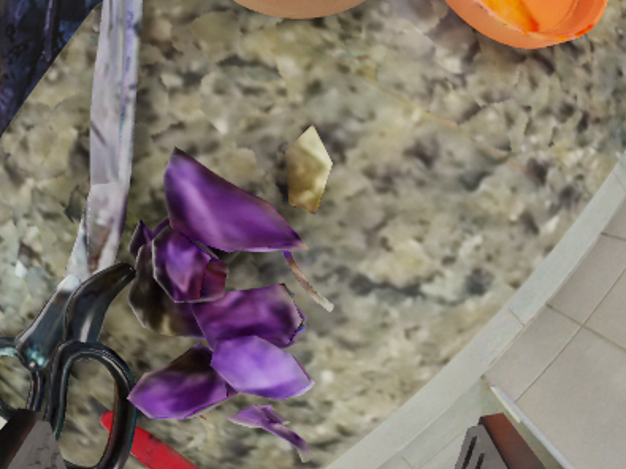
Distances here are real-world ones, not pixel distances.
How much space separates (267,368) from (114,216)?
69 millimetres

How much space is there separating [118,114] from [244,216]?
5.7 cm

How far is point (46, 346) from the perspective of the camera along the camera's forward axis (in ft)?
0.468

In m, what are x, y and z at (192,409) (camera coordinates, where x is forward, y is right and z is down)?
(0.124, -0.034, 0.052)

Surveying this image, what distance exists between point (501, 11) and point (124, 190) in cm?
14.8

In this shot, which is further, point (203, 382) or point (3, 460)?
point (203, 382)

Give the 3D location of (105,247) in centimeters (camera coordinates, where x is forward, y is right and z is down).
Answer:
(13.9, -6.8, 0.6)

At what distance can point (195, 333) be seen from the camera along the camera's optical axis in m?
0.132

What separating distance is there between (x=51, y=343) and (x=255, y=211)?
9.6cm

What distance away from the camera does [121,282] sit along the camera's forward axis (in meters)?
0.134

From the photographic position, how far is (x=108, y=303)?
136 mm

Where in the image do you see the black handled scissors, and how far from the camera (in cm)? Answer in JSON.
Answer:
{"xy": [116, 62], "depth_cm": 12.8}

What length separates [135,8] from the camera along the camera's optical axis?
0.424ft

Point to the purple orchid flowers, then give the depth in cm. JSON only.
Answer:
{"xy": [200, 236], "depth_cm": 11.4}

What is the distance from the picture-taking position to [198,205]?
11.2 cm

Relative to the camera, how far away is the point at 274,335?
0.135 metres

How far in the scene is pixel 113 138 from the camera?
13.3 cm
